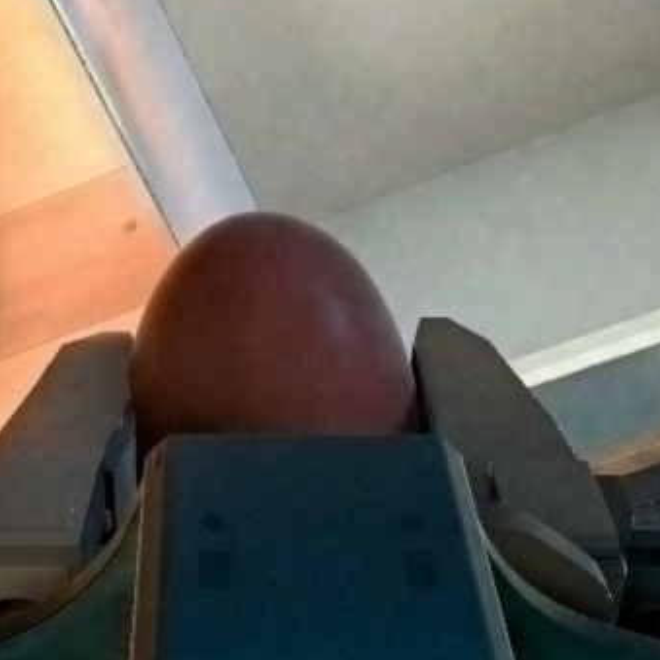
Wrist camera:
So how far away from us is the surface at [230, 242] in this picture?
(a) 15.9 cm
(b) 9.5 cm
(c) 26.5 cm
a
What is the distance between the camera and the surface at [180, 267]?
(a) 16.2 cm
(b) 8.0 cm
a
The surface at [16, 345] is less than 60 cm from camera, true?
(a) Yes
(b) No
a
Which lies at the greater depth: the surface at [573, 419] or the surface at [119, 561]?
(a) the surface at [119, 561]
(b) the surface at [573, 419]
b
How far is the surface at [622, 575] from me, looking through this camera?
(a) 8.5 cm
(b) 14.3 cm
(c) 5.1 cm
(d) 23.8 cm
b
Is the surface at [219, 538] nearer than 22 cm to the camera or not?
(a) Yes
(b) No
a
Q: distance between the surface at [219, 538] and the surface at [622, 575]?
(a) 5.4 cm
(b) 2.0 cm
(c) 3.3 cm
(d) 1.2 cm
a
